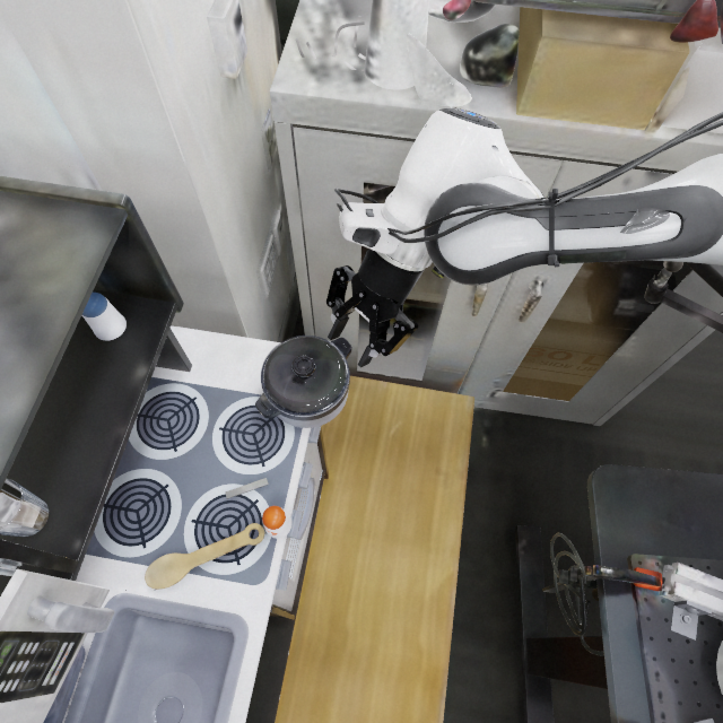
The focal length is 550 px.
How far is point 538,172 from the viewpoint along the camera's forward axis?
34.45 inches

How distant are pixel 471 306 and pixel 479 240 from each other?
2.402 feet

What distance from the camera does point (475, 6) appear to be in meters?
0.84

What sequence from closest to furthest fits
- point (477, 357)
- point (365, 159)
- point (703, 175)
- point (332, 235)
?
point (703, 175) → point (365, 159) → point (332, 235) → point (477, 357)

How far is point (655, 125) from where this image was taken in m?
0.78

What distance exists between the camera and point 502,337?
1335mm

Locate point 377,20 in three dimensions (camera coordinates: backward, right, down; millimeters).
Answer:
(-746, 22, -461)

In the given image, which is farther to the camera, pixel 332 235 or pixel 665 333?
pixel 665 333

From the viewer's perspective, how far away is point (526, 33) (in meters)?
0.81

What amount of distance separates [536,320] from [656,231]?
78.7 cm

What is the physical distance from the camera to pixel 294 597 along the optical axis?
3.585ft

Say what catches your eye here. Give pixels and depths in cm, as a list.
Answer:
- white container (109,329): 61.0 cm
- grey pot (301,423): 76.9 cm
- carton (563,60): 71.9 cm
- black pot lid (315,362): 76.4 cm
- wooden utensil (167,571): 70.5 cm

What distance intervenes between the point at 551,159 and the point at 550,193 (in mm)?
402

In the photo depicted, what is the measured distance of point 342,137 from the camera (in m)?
0.87

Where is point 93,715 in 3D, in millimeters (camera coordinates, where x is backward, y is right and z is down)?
(-663, -322, 426)

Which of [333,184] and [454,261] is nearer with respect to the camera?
[454,261]

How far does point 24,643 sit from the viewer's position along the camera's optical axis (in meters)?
0.40

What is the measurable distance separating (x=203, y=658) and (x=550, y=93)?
895 mm
